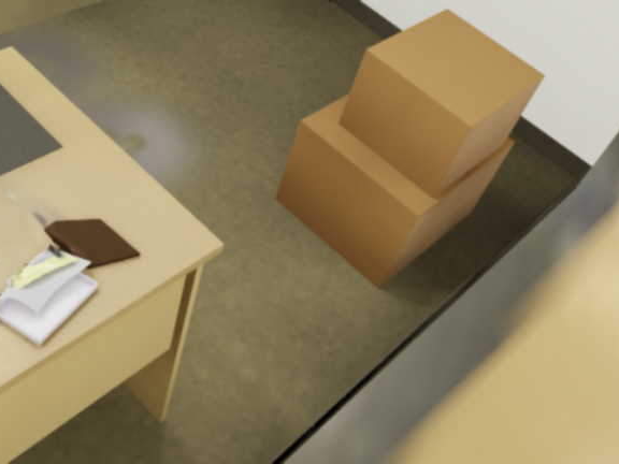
Question: How far is point [119, 374] from where the picture was taken? Roughly is fine.
Answer: around 5 feet

Question: How far is point [427, 149] from where the picture was taken? Roughly is fine.
Answer: around 7 feet

Question: How far is point [403, 101] from where the picture was taken? Roughly is fine.
Answer: around 7 feet

Question: How far is the pale yellow paper at [47, 266] from where the picture was taken? Roughly is fine.
Answer: around 4 feet

Question: How far is the dark flat slab at [73, 233] from where the picture was taken? Roughly is fine.
Answer: around 5 feet

Question: How far is point [412, 105] from where the picture was taken? Roughly is fine.
Answer: around 7 feet

Question: What's the range from the camera to point [360, 385]? Roughly is fine.
Answer: around 7 feet

